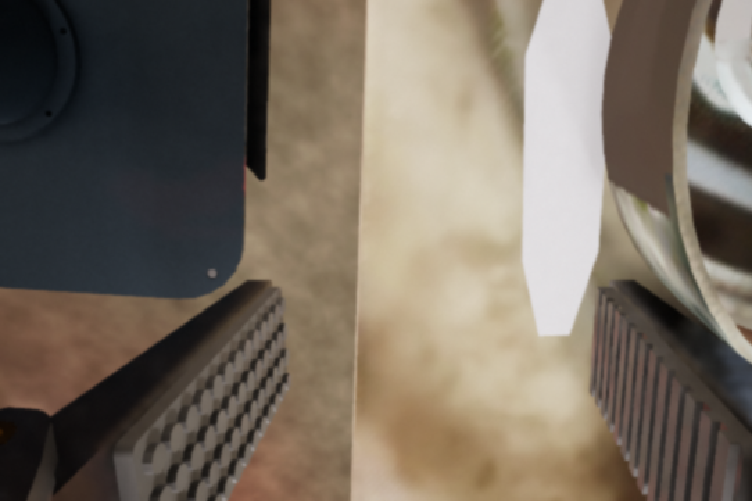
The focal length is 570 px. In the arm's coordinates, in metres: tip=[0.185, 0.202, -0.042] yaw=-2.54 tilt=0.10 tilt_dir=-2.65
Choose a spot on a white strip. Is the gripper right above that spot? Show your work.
White strip: pixel (558, 163)
Spot straight below the gripper: (430, 287)
Gap right in the image ≈ 0.030 m
Gap up in the image ≈ 0.031 m
Image right, in the arm's axes = (cos(yaw), sin(yaw)) = (cos(-2.54), sin(-2.54)) = (-0.824, -0.566)
Image up, in the arm's axes = (-sin(yaw), cos(yaw)) = (0.566, -0.824)
Move = gap right × image right + gap up × image up = 0.030 × (-0.824, -0.566) + 0.031 × (0.566, -0.824) = (-0.007, -0.043) m
Goal = tip + move = (0.185, 0.202) + (-0.007, -0.043) = (0.178, 0.159) m
Distance to move = √((-0.007)² + (-0.043)²) = 0.044 m
Lined up (within 0.02 m)? 0.044 ≥ 0.02, so no
